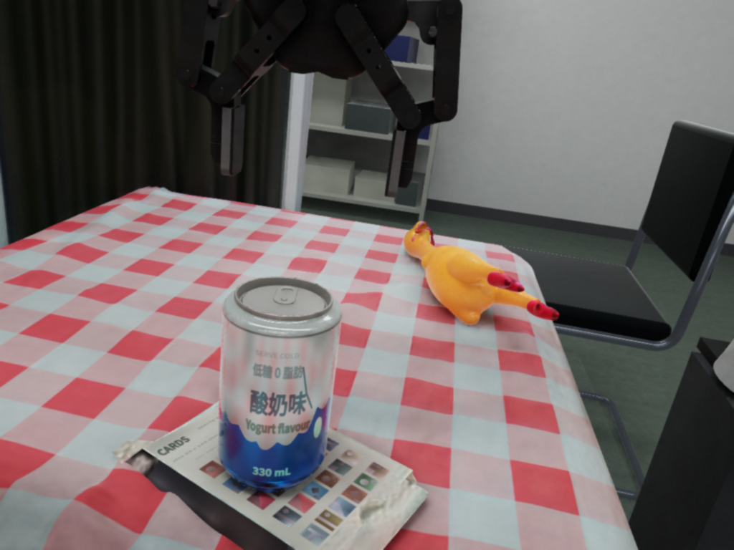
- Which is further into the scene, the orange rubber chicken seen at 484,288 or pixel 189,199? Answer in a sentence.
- Of the pair the orange rubber chicken seen at 484,288 and pixel 189,199, the one farther out is pixel 189,199.
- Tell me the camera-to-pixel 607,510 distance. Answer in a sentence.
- Pixel 607,510 sits 36.4cm from the camera.
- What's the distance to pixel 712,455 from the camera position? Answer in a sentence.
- From the lens, pixel 712,455 is about 53.0cm away.
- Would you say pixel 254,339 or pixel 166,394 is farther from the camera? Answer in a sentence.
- Looking at pixel 254,339 and pixel 166,394, the one further back is pixel 166,394.
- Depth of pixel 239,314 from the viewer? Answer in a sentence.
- Measured from the camera, pixel 239,314 is 29.4cm away.
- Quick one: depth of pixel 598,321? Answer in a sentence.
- The depth of pixel 598,321 is 133.6cm.
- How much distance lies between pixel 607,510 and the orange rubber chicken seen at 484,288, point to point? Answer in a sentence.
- The distance separating pixel 607,510 and the orange rubber chicken seen at 484,288 is roughly 25.1cm.
